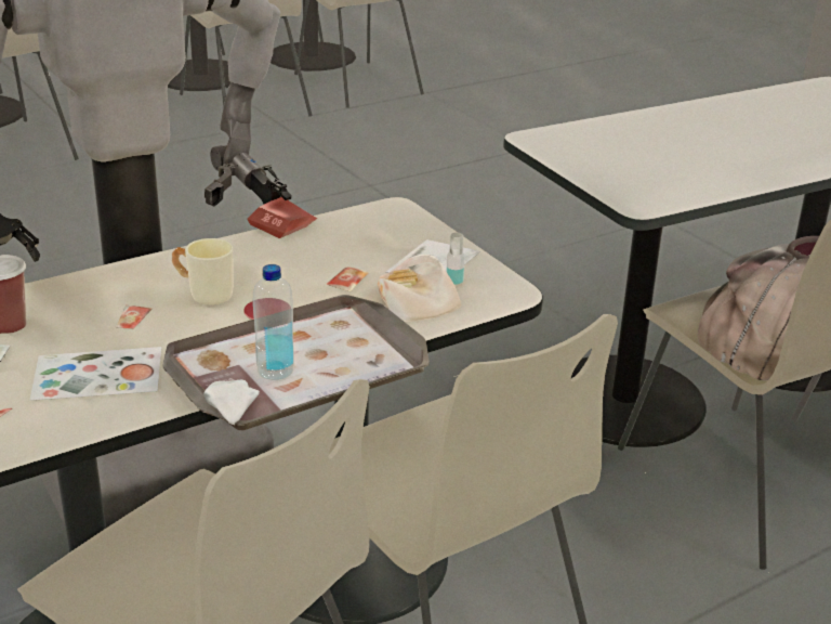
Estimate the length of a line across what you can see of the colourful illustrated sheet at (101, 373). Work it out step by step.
True span ≈ 21.0 cm
Endpoints: (34, 378), (158, 369)
Apparent span = √((158 - 34)² + (378 - 369)²) = 124 px
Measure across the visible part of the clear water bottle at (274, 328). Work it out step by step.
True span ≈ 6.3 cm
Endpoints: (255, 329), (292, 328)
Apparent span = √((292 - 255)² + (329 - 328)²) = 37 px
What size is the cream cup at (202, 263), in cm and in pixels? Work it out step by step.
True span ≈ 12.7 cm
Endpoints: (202, 239), (202, 304)
Apparent span = 304 - 239 = 65 px
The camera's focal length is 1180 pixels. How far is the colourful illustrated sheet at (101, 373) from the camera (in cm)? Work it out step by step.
Depth = focal length × true span / apparent span = 1180 × 21.0 / 124 = 199.8 cm
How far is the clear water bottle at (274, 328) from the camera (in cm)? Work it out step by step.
Depth = focal length × true span / apparent span = 1180 × 6.3 / 37 = 200.9 cm
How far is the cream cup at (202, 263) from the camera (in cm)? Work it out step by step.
Depth = focal length × true span / apparent span = 1180 × 12.7 / 65 = 230.6 cm
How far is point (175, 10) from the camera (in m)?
2.313
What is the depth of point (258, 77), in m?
2.720
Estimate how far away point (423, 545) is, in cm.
217.3
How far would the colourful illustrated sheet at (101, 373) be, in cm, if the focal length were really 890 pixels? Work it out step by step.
Depth = focal length × true span / apparent span = 890 × 21.0 / 124 = 150.7 cm
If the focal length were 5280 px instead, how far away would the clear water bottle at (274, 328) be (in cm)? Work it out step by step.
Depth = focal length × true span / apparent span = 5280 × 6.3 / 37 = 899.0 cm
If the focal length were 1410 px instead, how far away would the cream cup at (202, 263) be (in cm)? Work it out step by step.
Depth = focal length × true span / apparent span = 1410 × 12.7 / 65 = 275.5 cm
